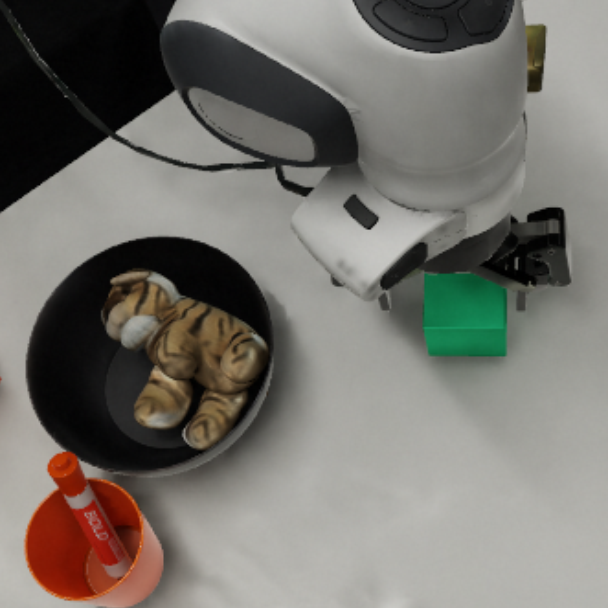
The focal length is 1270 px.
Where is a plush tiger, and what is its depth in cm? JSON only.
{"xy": [225, 362], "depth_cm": 81.4}
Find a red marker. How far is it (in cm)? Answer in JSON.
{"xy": [114, 551], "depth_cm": 82.5}
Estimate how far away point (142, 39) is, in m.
1.026
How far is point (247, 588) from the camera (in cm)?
83.8
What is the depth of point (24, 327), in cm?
93.8
